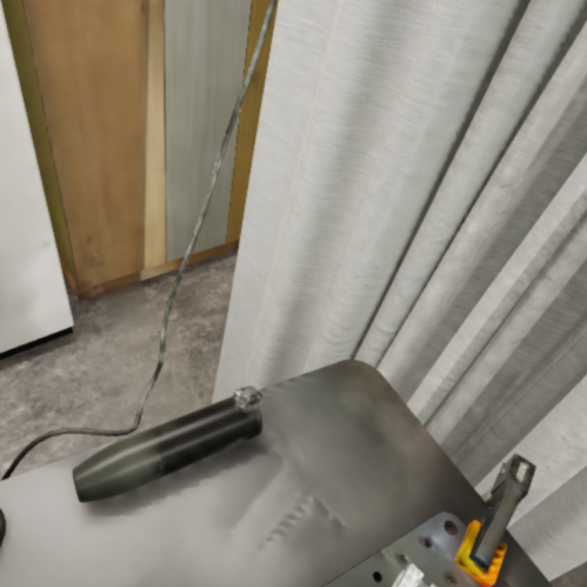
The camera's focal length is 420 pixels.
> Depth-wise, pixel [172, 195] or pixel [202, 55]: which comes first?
Pixel [202, 55]
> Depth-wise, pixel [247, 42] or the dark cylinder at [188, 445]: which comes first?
The dark cylinder at [188, 445]
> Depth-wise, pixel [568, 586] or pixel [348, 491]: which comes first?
Pixel [348, 491]
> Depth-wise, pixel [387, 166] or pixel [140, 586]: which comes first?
Pixel [140, 586]
